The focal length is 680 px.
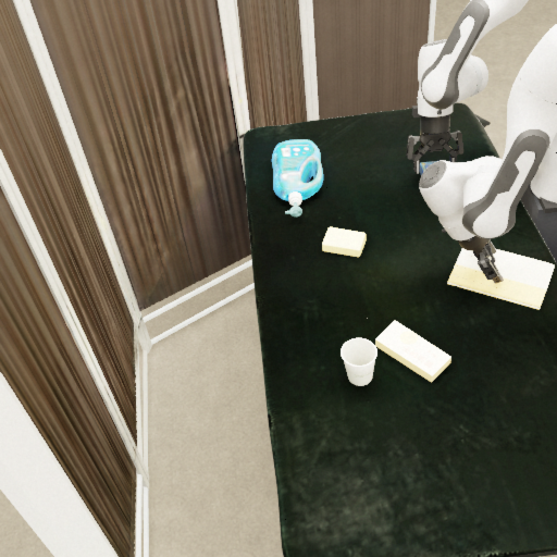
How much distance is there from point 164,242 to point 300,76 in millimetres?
842

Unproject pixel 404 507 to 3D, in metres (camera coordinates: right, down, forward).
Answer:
(0.228, 0.415, 1.227)

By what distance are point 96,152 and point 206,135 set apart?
0.359 m

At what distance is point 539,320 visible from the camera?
4.917ft

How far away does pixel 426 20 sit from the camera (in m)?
2.628

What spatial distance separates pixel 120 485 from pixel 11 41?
1.115m

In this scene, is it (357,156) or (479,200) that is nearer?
(479,200)

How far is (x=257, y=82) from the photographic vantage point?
7.201 feet

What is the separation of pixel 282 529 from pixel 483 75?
1.120 metres

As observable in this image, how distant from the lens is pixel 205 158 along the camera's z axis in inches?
85.06

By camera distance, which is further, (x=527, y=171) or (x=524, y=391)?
(x=524, y=391)

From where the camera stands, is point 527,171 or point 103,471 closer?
point 527,171

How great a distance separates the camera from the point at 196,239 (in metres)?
2.341

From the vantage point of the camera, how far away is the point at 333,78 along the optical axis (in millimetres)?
2648

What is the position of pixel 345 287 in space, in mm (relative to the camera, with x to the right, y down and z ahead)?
(160, 22, 1622)

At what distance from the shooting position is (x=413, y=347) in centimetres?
144.7

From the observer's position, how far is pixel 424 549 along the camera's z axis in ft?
3.839
